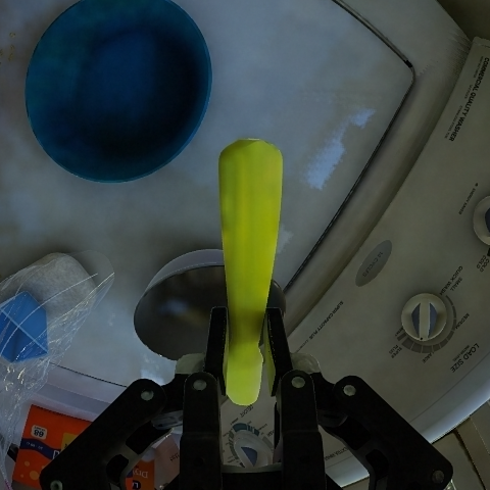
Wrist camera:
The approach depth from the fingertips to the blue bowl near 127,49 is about 8.5 cm.
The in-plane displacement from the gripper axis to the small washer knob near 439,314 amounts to 15.2 cm to the right and 3.0 cm down.
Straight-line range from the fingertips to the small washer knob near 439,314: 15.6 cm.
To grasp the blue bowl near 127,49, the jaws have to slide left.
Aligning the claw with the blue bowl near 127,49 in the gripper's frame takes 7.6 cm to the left and 14.1 cm up.
